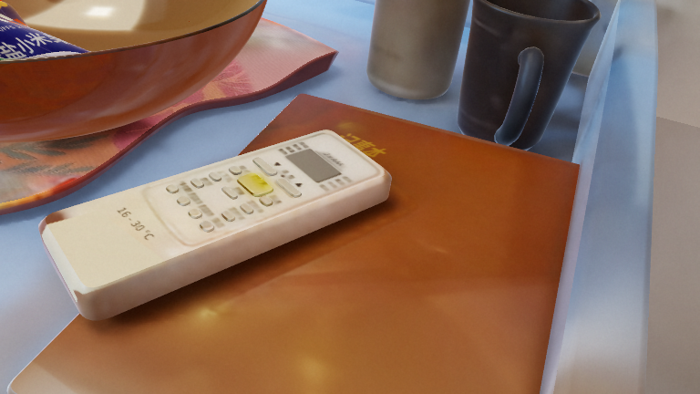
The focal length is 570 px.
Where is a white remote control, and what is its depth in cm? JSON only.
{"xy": [283, 184], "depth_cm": 25.9}
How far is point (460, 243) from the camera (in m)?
0.266
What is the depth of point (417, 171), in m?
0.315
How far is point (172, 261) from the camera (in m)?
0.216
